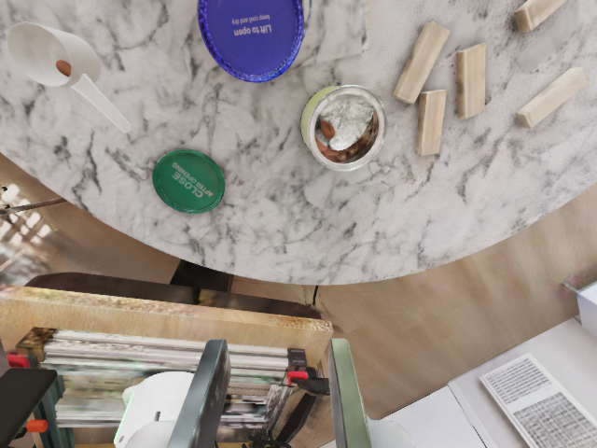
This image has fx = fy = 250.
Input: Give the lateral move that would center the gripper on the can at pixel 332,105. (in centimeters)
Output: right 4.2 cm
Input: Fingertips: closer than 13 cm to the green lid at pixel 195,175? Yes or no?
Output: no
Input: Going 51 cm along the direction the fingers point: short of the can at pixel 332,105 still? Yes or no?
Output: no
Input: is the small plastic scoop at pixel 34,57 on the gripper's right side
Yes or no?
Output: no
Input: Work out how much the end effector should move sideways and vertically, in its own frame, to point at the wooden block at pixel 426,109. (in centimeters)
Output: right 16.4 cm and up 8.1 cm
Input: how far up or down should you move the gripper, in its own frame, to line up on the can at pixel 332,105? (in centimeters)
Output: up 8.7 cm
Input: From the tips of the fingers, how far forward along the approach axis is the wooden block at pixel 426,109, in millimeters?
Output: 268 mm
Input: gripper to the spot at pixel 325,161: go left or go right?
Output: right
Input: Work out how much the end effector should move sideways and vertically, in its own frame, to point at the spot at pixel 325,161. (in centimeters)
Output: right 3.7 cm and up 3.2 cm
